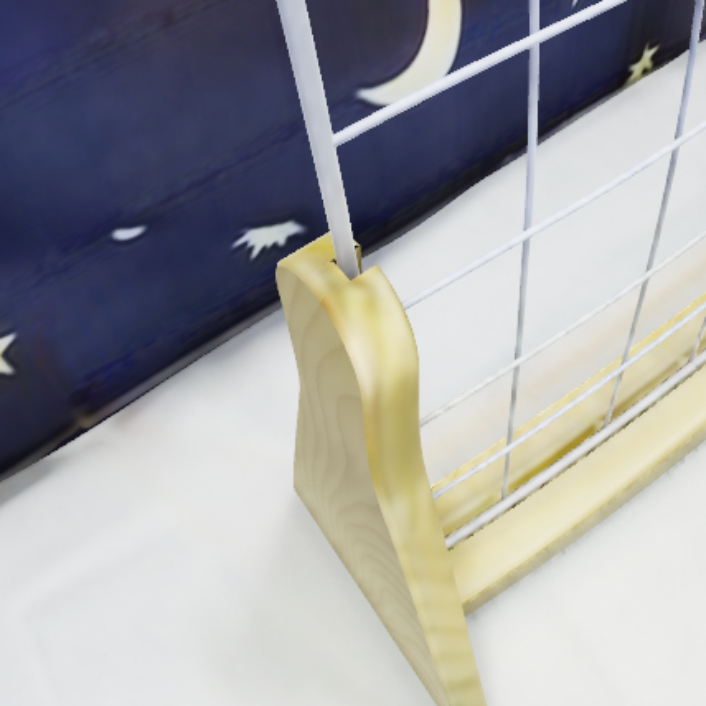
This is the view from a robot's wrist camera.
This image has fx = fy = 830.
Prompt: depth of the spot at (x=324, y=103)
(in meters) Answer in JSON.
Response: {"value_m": 0.117}

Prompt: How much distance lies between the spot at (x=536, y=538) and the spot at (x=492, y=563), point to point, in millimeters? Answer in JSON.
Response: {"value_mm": 19}

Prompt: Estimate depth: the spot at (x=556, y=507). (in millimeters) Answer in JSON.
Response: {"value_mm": 300}

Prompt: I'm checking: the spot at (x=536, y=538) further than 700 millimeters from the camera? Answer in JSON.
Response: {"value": false}

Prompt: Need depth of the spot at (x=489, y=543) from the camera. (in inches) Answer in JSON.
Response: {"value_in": 11.6}

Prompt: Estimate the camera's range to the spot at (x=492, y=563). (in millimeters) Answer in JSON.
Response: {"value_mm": 291}

